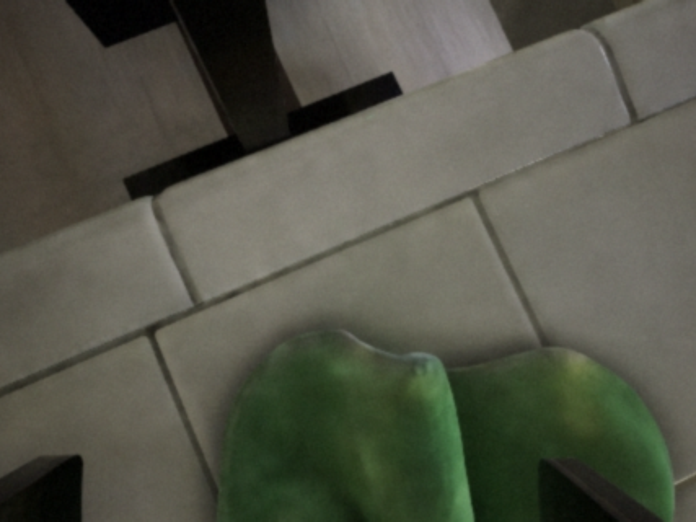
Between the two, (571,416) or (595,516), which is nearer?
(595,516)

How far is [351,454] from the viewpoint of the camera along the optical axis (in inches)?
4.77

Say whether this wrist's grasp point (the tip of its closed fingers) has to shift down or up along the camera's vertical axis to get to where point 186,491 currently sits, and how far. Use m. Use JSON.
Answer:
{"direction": "down", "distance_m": 0.021}

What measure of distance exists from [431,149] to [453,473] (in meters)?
0.095

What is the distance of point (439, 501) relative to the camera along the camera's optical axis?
0.330 ft

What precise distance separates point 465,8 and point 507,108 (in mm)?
1174

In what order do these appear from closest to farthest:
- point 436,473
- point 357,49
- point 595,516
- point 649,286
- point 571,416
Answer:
point 595,516 < point 436,473 < point 571,416 < point 649,286 < point 357,49

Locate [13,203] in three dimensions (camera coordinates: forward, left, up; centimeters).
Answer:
(104.8, 74.8, 13.0)

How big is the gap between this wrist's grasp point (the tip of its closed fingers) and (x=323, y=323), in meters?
0.054

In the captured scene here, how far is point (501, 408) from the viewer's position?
0.131 m

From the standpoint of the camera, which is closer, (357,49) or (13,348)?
(13,348)

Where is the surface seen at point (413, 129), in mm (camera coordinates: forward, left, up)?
(147, -21, 42)

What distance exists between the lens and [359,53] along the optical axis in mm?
1118

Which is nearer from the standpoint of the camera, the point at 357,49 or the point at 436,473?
the point at 436,473

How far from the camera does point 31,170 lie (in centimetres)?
105.7

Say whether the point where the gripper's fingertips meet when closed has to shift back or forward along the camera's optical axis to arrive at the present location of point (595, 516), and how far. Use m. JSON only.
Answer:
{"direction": "back", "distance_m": 0.033}

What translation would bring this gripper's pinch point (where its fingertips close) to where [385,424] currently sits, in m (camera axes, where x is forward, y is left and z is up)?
(0.010, -0.015, 0.008)

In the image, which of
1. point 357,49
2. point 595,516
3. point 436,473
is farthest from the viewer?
point 357,49

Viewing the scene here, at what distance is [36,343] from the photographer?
0.452ft

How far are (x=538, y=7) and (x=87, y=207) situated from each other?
103.5cm

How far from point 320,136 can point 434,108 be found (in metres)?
0.038

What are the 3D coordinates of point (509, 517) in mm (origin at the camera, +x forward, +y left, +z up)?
(125, -44, -70)

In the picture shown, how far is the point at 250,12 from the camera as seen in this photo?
559 millimetres

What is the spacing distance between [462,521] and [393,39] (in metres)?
1.189

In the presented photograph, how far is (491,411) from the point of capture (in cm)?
13.1

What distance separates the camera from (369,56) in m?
1.118

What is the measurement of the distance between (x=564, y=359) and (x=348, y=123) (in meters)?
0.101
